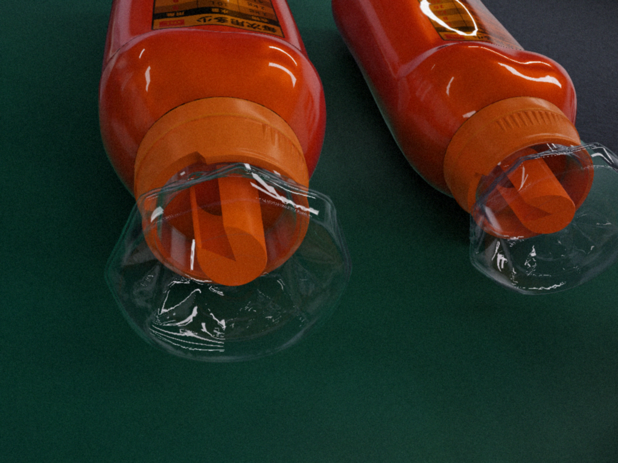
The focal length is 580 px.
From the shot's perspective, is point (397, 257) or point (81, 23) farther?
point (81, 23)

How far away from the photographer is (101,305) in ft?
0.60

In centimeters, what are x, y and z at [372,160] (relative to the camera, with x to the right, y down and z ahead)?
(3.2, -3.6, 29.7)

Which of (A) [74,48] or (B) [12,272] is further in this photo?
(A) [74,48]

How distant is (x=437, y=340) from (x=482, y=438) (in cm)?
3.8

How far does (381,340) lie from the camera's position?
7.81 inches

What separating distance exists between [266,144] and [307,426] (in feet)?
0.27

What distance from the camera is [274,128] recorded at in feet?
0.58

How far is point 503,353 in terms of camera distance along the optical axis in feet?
0.68

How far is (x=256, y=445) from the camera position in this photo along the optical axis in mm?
158

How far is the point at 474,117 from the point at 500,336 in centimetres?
8.8

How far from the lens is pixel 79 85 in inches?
11.55

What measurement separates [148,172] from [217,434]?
0.250 ft

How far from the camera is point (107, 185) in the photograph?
234 millimetres

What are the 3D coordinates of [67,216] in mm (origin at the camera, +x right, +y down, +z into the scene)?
(-88, -5, 214)

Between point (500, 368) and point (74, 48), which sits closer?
point (500, 368)

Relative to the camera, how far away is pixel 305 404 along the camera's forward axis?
0.563 feet

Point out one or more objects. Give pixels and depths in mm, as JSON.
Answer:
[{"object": "clear cap", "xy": [250, 261], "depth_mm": 149}]
